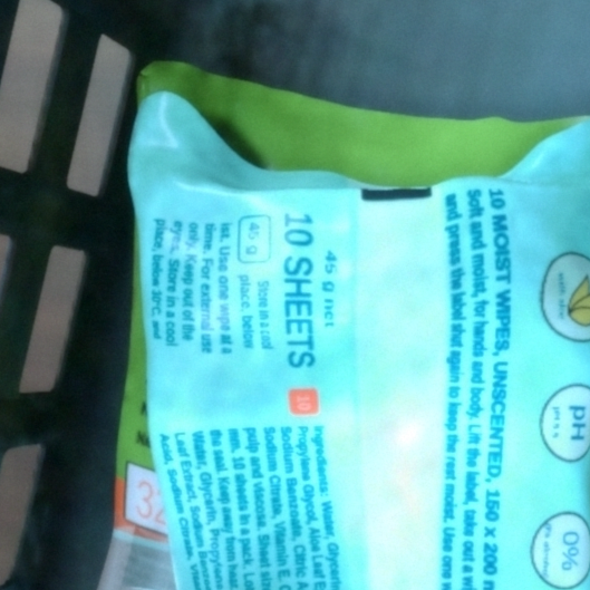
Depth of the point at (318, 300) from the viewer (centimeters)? 14.4
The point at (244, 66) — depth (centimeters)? 20.1
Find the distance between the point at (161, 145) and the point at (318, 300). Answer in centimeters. 3.4
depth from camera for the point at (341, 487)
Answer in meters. 0.151
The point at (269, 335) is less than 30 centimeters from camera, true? yes
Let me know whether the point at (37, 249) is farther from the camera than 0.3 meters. no
